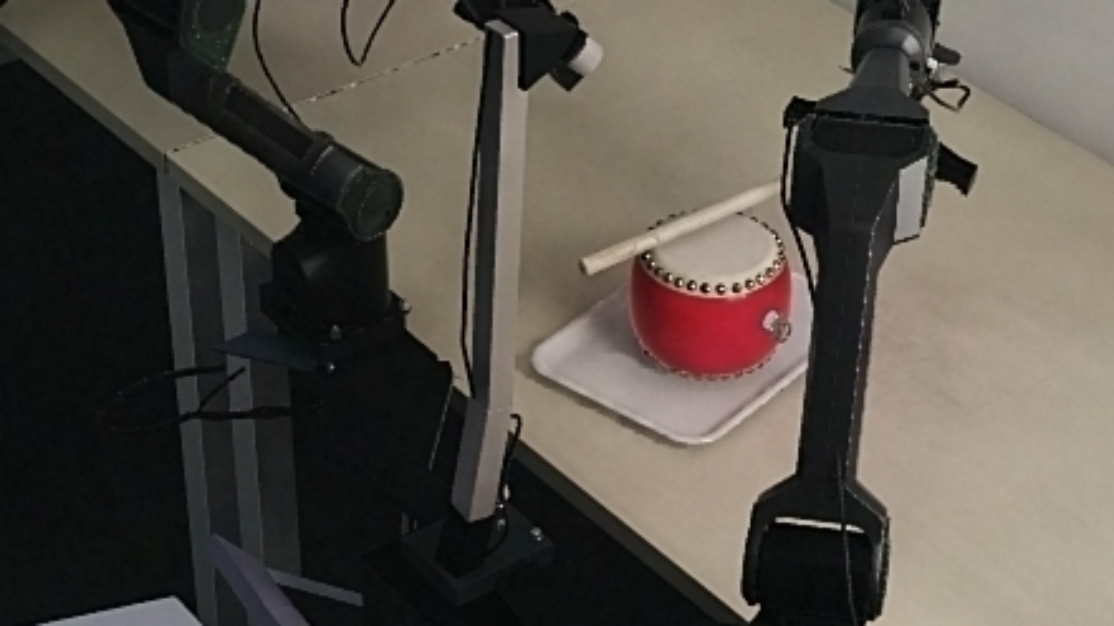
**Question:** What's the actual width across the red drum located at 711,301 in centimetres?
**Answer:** About 14 cm, judging by the image.

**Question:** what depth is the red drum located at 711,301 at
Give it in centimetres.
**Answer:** That's 230 cm.

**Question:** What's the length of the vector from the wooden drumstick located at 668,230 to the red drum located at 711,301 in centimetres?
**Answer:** ~8 cm

